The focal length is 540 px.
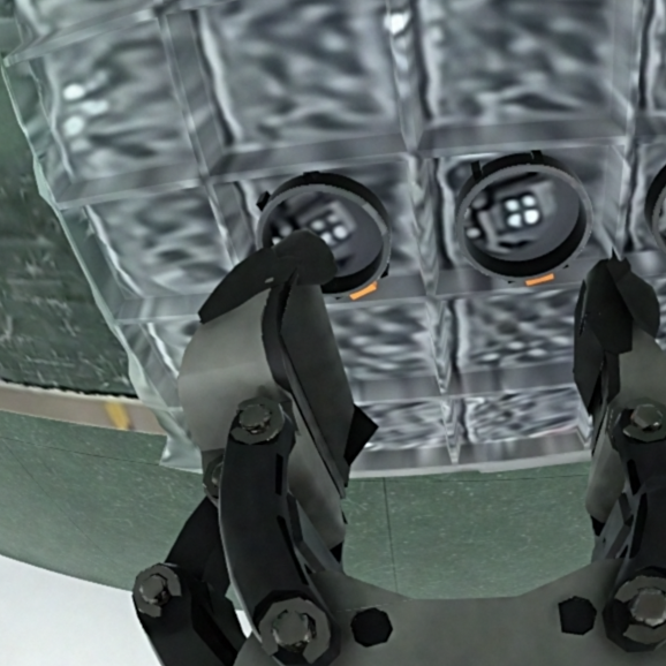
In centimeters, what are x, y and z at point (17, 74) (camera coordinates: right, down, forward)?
(-11.9, -8.4, 15.9)

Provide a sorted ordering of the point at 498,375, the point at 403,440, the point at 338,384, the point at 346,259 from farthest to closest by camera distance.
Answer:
the point at 403,440
the point at 498,375
the point at 346,259
the point at 338,384

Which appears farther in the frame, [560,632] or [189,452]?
[189,452]

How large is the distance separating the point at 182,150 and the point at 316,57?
0.06 meters

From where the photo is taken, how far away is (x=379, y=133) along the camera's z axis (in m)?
0.17

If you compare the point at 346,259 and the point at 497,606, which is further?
the point at 346,259

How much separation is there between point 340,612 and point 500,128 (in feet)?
0.47

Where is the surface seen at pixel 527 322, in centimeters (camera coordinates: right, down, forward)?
(7.9, -0.4, 21.3)

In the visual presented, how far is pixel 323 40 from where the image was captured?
147 mm

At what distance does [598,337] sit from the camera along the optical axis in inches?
3.85

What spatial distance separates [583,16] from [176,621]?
0.18 metres

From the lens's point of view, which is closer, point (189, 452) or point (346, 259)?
point (346, 259)

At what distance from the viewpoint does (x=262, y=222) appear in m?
0.18

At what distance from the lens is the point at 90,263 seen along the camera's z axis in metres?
0.21

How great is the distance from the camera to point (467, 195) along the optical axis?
16.3 cm

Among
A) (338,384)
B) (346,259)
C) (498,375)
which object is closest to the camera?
(338,384)

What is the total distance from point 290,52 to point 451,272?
9.9cm

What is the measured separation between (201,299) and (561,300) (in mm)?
147

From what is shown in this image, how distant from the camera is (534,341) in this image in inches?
8.67

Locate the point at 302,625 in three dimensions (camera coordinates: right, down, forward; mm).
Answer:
(-5, 35, 60)

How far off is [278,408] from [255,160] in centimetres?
11.3

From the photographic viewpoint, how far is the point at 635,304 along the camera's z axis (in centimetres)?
9.5

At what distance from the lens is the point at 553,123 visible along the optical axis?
0.497 feet
